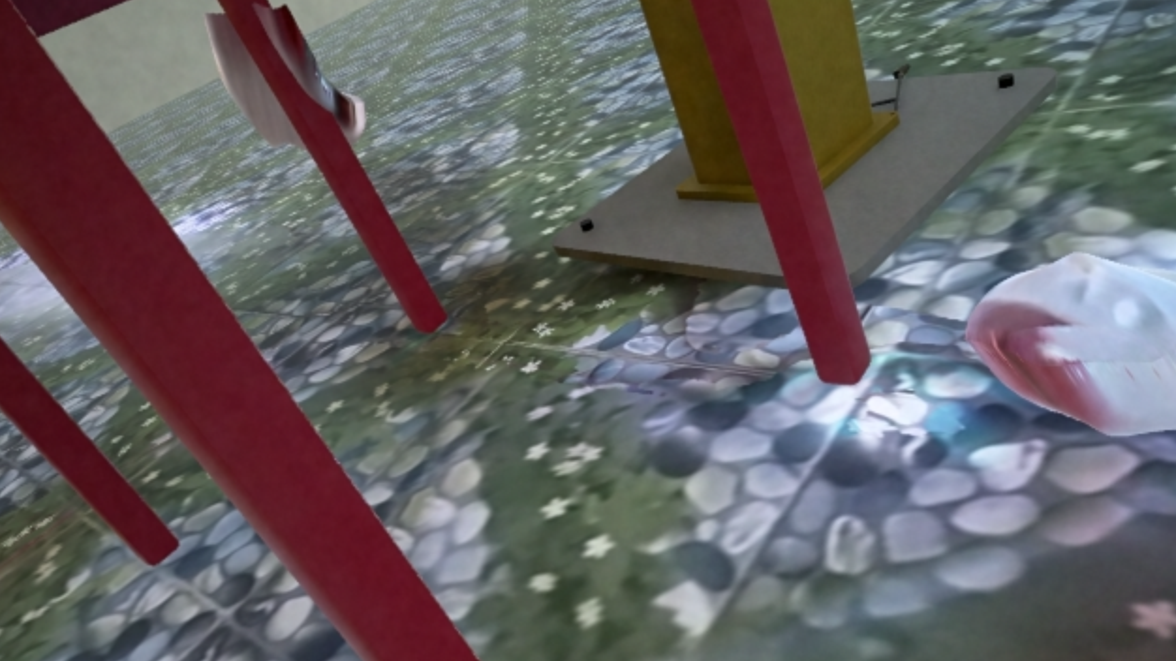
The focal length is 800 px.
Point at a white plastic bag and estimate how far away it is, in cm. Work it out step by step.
Position in the image: (1148, 352)
Edges: (1110, 435), (1141, 266)
Size in the image = √((1141 − 1110)² + (435 − 266)²) = 172 px
Real size ≈ 10.1 cm
Depth = focal length × real size / size in the image = 800 × 10.1 / 172 = 47.0 cm
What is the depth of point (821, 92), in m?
0.841
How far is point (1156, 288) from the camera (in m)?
0.455
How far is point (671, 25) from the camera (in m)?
0.836
